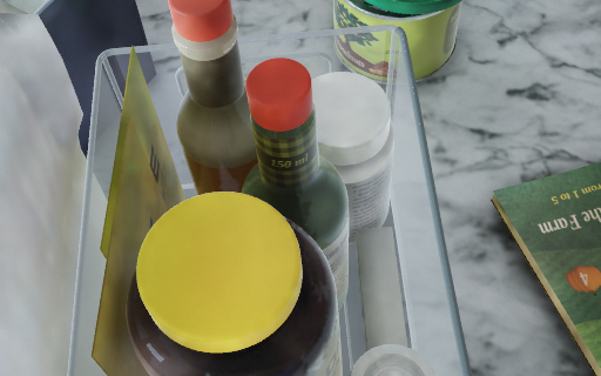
Need the farther of the pale rectangular block seen at <384, 267> and the surface at <233, 21> from the camera. -> the pale rectangular block seen at <384, 267>
Need the farther of the surface at <498, 86> and the surface at <375, 89> from the camera. -> the surface at <498, 86>
Need the farther of the surface at <541, 172> and the surface at <33, 186> from the camera. -> the surface at <541, 172>
Need the farther of the surface at <595, 226> and the surface at <35, 44> from the camera. -> the surface at <595, 226>
Not the pixel distance, the real one: how far is the surface at <595, 226> from the surface at <35, 44>? -> 0.316 m
